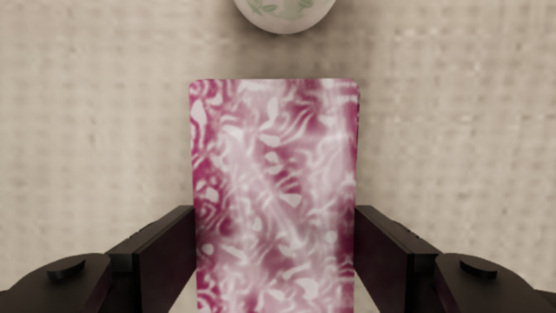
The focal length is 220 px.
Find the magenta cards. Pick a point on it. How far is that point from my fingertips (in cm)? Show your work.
Where the fingertips would meet: at (275, 233), depth ~ 8.1 cm
Magenta cards: at (306, 199), depth ~ 7.6 cm
Forward = object depth - fingertip depth = 7.6 - 8.1 = -0.5 cm
Right of the fingertips ~ 1.1 cm
Down from the fingertips ~ -1.3 cm
Total distance = sqrt(forward**2 + right**2 + down**2) = sqrt((-0.5)**2 + 1.1**2 + (-1.3)**2) = 1.8 cm
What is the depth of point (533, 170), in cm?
10.7
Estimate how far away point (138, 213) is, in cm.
10.8
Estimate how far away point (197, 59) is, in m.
0.10
